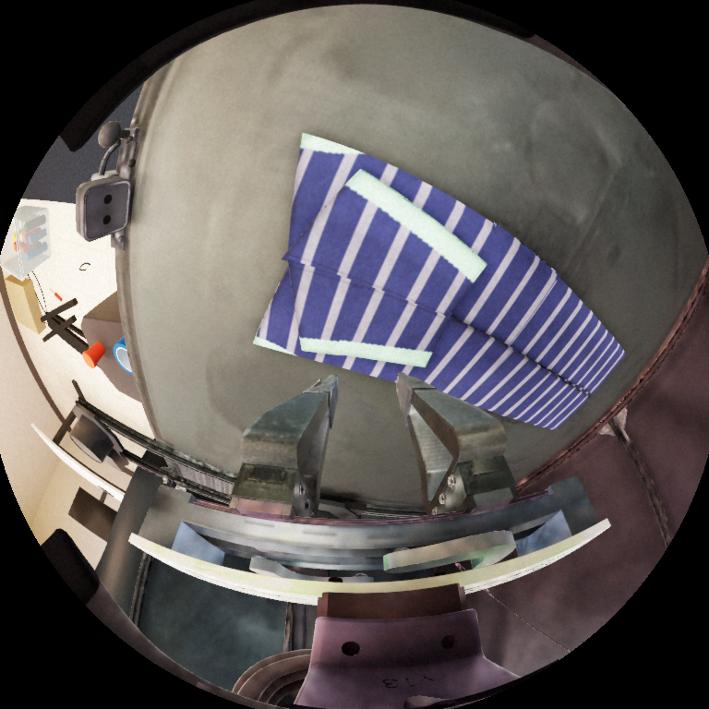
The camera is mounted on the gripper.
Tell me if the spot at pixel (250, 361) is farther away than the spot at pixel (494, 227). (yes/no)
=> Yes.
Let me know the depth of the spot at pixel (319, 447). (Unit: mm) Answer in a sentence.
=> The camera sees the spot at pixel (319, 447) at a depth of 114 mm.
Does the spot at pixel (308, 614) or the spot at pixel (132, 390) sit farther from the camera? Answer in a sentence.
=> Comparing the spot at pixel (132, 390) and the spot at pixel (308, 614), the more distant object is the spot at pixel (132, 390).
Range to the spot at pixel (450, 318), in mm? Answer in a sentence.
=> In camera coordinates, the spot at pixel (450, 318) has a depth of 188 mm.
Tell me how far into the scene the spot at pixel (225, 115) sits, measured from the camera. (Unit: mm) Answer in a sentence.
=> The distance between the lens and the spot at pixel (225, 115) is 103 mm.
